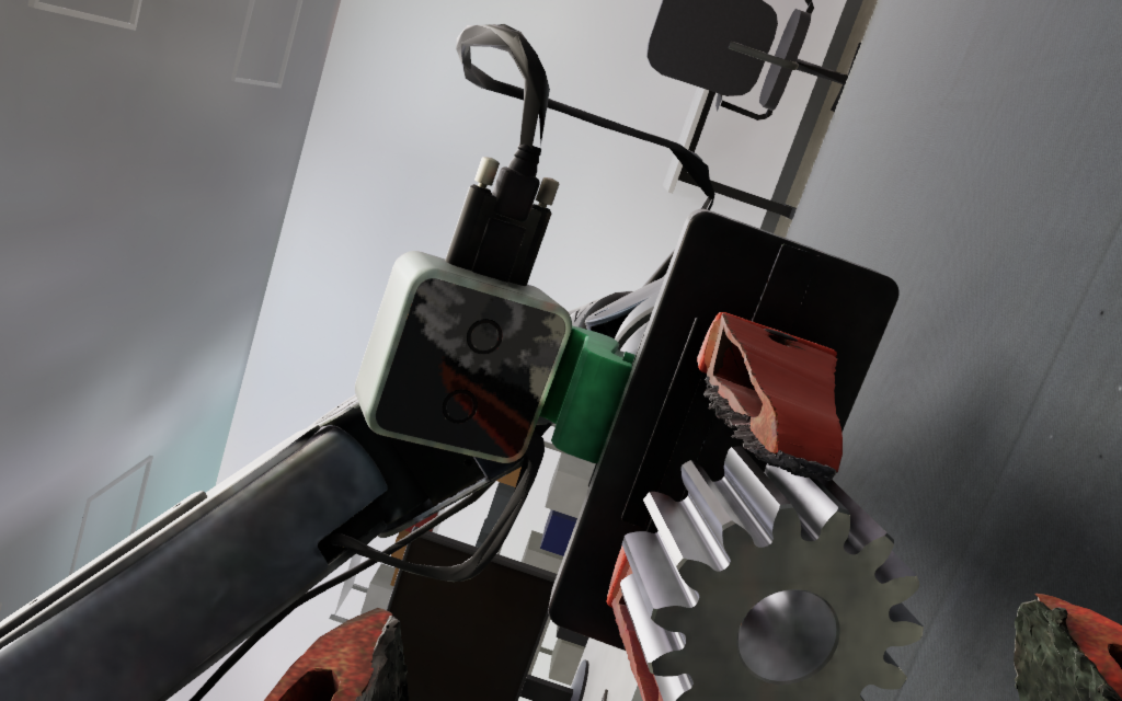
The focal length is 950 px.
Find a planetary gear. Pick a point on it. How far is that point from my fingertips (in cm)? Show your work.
Where the fingertips would meet: pixel (702, 686), depth ~ 10.0 cm
Planetary gear: pixel (770, 555), depth ~ 13.7 cm
Ahead = object depth - fingertip depth = 13.7 - 10.0 = 3.7 cm
Right of the fingertips ~ 1.5 cm
Down from the fingertips ~ -0.6 cm
Distance = sqrt(ahead**2 + right**2 + down**2) = sqrt(3.7**2 + 1.5**2 + (-0.6)**2) = 4.0 cm
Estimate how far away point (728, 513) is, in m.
0.14
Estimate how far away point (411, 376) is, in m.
0.22
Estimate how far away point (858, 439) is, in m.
0.52
